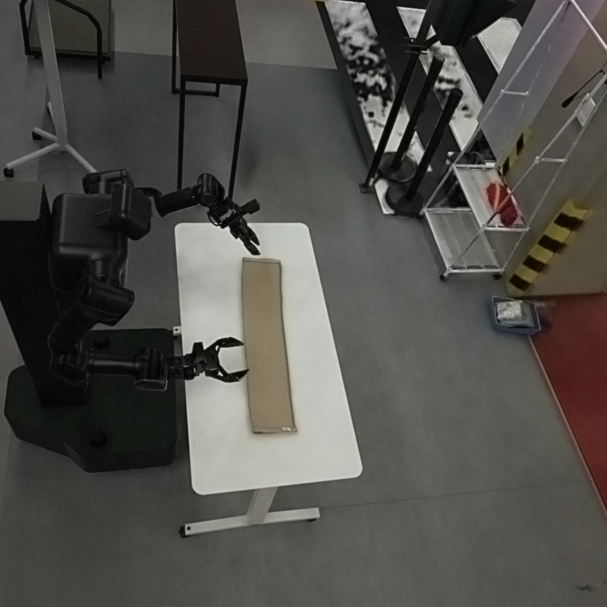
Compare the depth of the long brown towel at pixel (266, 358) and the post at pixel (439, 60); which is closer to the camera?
the long brown towel
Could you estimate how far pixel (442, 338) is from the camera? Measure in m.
3.56 m
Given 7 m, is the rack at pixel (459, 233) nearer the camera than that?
yes
